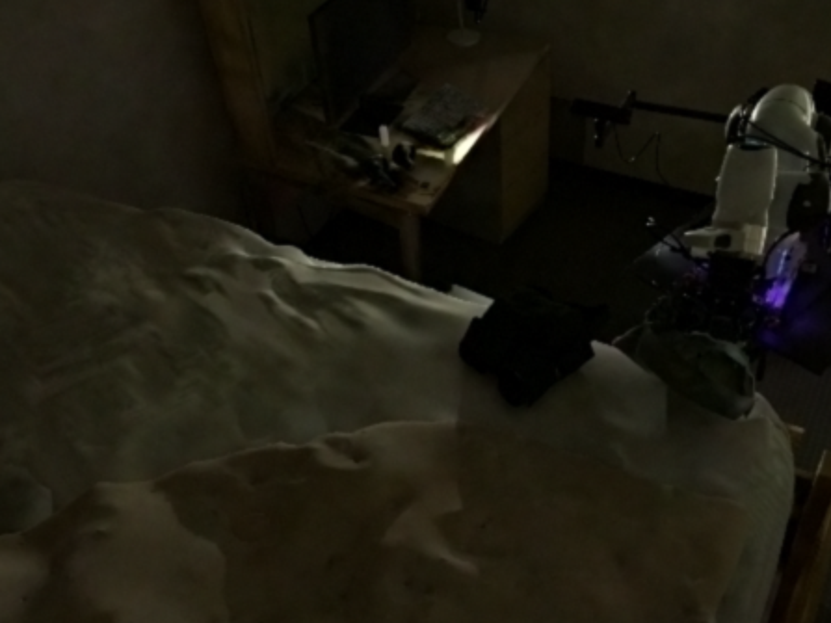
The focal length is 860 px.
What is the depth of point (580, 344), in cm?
151.7
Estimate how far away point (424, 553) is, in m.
1.195
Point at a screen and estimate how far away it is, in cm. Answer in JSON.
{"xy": [372, 41], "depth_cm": 293.1}
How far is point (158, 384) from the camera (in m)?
1.593
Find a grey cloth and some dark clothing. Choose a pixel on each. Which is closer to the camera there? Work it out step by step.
Grey cloth: pixel (670, 354), depth ~ 131.4 cm
Dark clothing: pixel (536, 330), depth ~ 148.9 cm
Compare the depths: 131.4 < 148.9
Closer to the camera: grey cloth
